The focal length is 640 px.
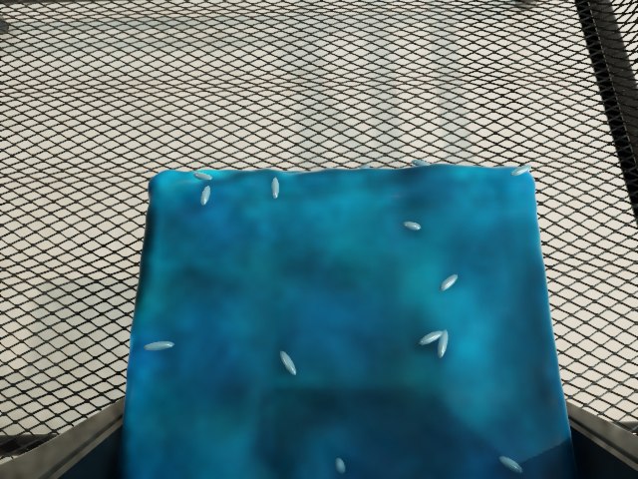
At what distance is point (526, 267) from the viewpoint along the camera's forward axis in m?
0.091

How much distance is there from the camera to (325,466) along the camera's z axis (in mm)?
80

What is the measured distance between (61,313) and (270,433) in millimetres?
216

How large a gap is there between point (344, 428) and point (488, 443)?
18mm

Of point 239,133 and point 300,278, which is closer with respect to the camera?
point 300,278

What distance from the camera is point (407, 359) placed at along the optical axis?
86 mm

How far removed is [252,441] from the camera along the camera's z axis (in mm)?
82

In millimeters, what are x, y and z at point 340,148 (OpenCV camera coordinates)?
(10, -43, 307)

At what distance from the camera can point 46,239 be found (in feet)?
0.548

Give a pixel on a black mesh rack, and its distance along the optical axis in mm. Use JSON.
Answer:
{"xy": [607, 60], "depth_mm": 220}

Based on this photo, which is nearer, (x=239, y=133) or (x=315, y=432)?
(x=315, y=432)

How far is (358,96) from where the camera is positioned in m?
0.321

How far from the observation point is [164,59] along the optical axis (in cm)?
33.5

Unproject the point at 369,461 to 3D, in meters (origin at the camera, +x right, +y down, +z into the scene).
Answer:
(0.006, 0.028, 0.080)

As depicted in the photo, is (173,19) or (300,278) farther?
(173,19)

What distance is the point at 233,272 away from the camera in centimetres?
9.1
